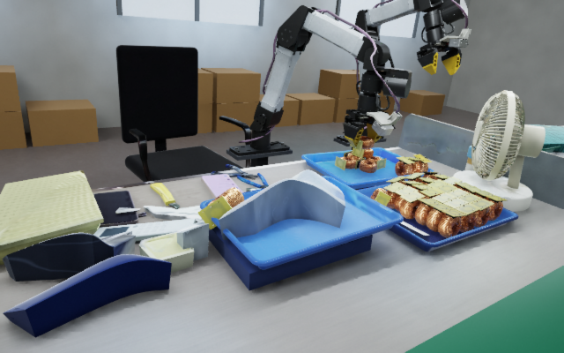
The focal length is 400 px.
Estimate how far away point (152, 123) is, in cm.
202.5
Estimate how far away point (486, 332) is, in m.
0.578
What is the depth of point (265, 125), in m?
1.252
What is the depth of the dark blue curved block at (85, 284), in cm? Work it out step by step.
Physical span ≈ 5.7 cm
Endpoints: (81, 271), (94, 309)
Apparent span = √((94 − 81)² + (309 − 271)²) = 40 px
Distance from the camera = focal length × physical span ÷ apparent span = 400 × 5.7 ÷ 40 = 57.0 cm
